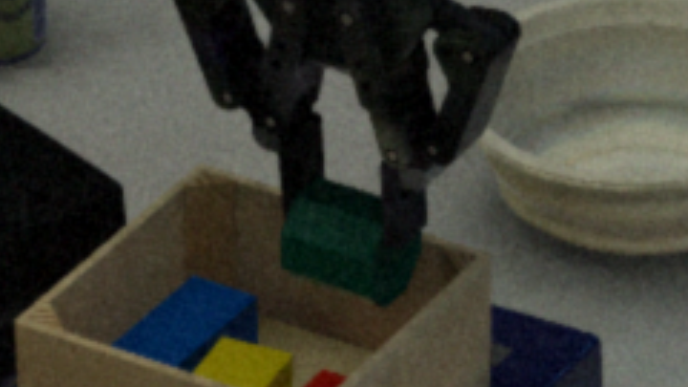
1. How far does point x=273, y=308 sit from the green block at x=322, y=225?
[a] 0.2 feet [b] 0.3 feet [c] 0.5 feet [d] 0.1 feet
b
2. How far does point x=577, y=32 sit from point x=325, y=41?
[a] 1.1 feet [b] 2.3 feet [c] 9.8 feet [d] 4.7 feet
a
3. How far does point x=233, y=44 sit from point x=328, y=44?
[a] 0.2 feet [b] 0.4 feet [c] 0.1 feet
a
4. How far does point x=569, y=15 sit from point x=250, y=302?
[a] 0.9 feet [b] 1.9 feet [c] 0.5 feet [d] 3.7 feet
a
